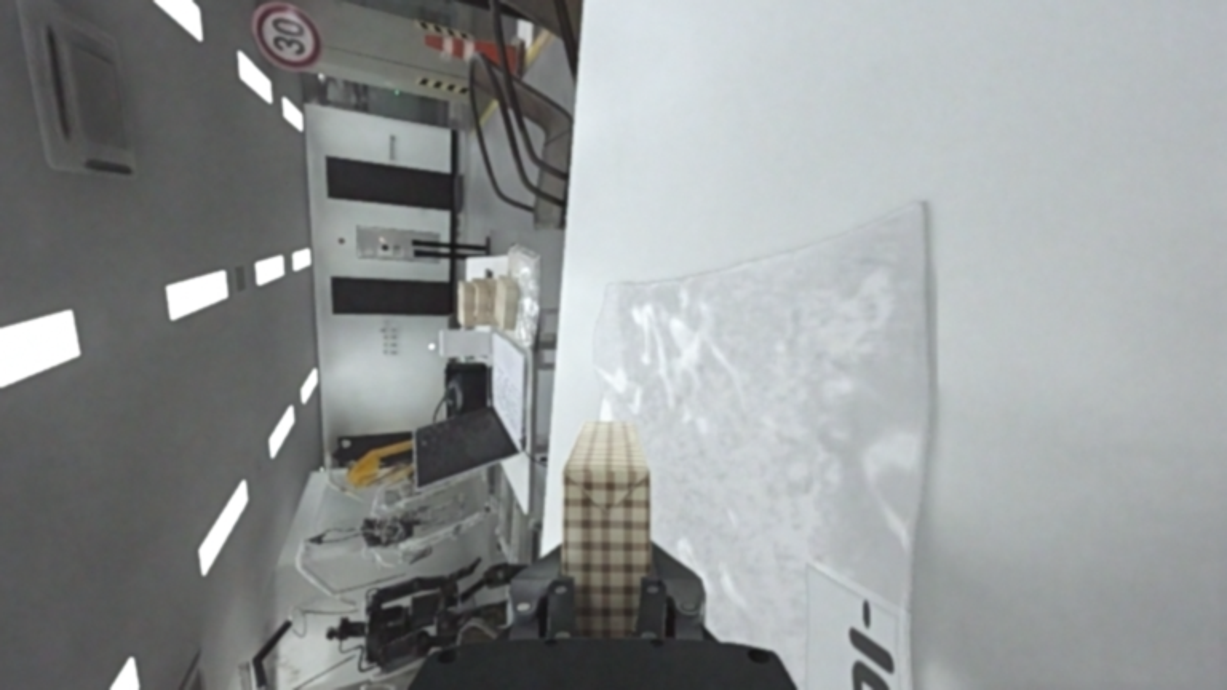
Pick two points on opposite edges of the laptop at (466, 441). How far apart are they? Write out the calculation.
True size ~ 32.1 cm
Endpoints: (427, 488), (527, 371)
Size in pixels = sqrt((527 - 427)**2 + (488 - 371)**2) = 154 px
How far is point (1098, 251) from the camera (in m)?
0.094
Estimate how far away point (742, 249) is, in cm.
19.6
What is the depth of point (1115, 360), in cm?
9.2
